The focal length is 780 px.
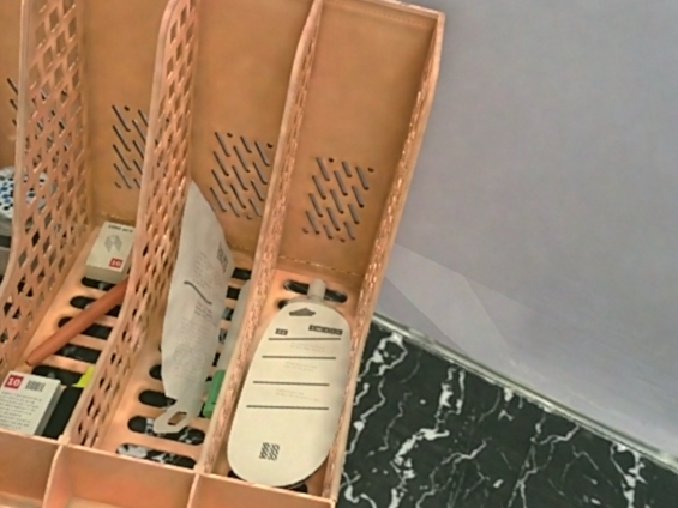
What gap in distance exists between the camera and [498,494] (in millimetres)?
587

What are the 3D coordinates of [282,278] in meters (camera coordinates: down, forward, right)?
(0.022, 0.697, -0.050)

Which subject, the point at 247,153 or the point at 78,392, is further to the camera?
the point at 247,153

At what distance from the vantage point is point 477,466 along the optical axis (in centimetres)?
60.0

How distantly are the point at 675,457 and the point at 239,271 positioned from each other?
1.340 feet

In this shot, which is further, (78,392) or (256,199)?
(256,199)

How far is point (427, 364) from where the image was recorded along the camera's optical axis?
66.2 cm

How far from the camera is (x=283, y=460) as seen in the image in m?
0.52

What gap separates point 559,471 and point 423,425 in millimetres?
113

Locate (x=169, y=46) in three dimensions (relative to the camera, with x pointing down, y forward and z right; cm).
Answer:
(-12.8, 48.3, -10.4)

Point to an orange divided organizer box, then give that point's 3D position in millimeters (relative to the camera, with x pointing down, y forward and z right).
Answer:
(60, 8), at (-160, 514, -181)

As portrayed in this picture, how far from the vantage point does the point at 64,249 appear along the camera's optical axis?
635mm

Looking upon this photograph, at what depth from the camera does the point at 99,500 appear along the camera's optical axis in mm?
502

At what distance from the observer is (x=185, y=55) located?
20.75 inches

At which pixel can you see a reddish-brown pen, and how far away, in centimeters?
(106,300), 63.1 centimeters

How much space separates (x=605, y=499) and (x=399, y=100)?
0.34 meters

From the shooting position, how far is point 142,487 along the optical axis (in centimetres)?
48.2

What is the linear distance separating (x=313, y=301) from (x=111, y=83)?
23.5 centimetres

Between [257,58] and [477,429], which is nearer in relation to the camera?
[257,58]
